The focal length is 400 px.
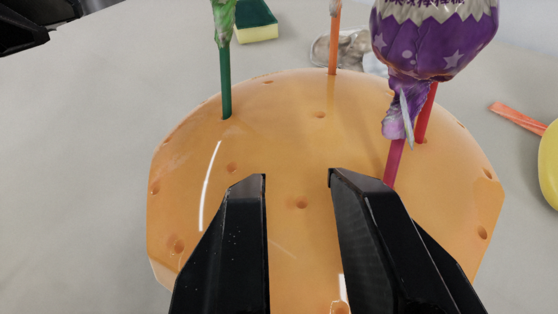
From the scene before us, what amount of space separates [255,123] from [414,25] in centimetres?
8.3

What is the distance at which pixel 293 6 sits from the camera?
0.742m

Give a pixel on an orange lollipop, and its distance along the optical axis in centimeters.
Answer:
(332, 64), 17.5 centimeters

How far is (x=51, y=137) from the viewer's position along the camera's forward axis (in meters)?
0.507

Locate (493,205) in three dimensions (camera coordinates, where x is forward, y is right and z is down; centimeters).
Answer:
(14.6, 7.9, 1.8)

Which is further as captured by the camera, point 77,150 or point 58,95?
point 58,95

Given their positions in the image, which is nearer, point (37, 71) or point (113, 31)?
point (37, 71)

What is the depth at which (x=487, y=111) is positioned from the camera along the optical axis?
0.499 m

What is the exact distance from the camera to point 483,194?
14.6cm

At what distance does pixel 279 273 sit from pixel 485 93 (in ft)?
1.644

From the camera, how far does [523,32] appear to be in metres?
0.593

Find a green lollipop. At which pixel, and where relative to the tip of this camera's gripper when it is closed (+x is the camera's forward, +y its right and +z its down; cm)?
[224,29], offset (2.8, -2.3, -4.9)

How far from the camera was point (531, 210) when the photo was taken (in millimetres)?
390

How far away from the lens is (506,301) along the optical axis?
12.88 inches

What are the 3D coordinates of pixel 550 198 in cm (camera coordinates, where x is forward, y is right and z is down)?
(37.9, 25.9, 4.0)

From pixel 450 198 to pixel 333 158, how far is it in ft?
0.139

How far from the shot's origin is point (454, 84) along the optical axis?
543 millimetres

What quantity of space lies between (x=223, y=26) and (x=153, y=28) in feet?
2.093

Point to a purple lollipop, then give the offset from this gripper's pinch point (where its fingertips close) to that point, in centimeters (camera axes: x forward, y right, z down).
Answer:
(456, 30), offset (-2.8, 3.0, -3.1)

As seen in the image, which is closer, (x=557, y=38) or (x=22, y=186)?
(x=22, y=186)
